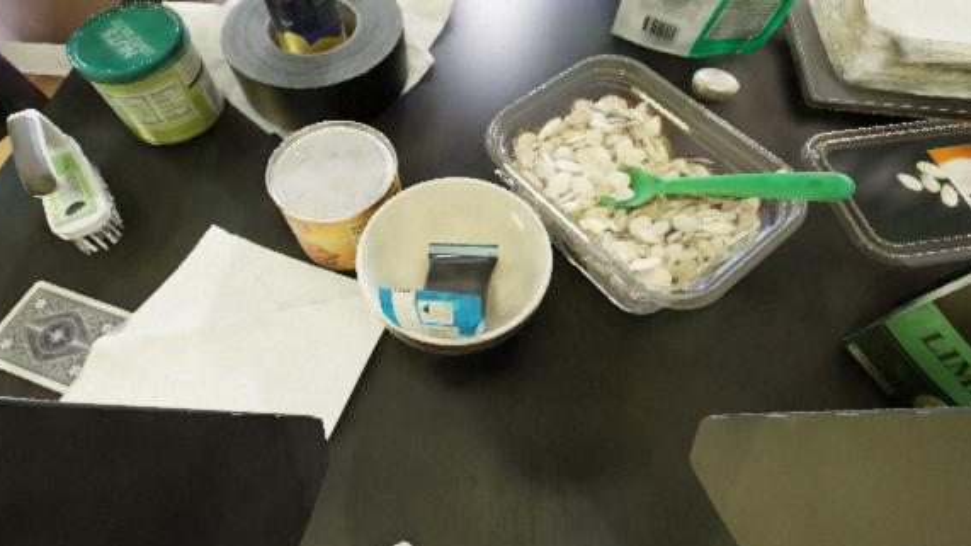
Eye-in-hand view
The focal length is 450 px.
How big is the gap between the gripper tips and the green spoon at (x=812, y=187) in m? Reply in plain English. Answer: 0.289m.
Could you estimate how far the playing card at (x=63, y=325) is from the fingertips of the gripper in m? Reply in plain English. Answer: 0.365m.
am I lined up on the bowl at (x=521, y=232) to within 0.051m Answer: yep
Looking at this photo, what's the depth of the bowl in m? Reply in plain English. Answer: 0.294m.
How far the fingers are from the point at (x=444, y=429) in m? Reply in plain English. Answer: About 0.202m.
